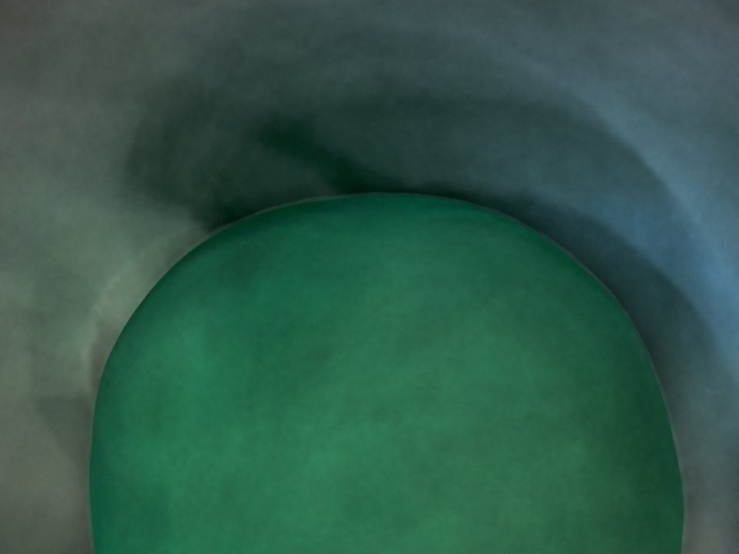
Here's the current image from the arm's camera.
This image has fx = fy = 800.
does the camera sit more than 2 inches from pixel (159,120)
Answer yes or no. Yes
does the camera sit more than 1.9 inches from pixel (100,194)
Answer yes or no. Yes
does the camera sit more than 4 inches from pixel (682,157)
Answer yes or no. No
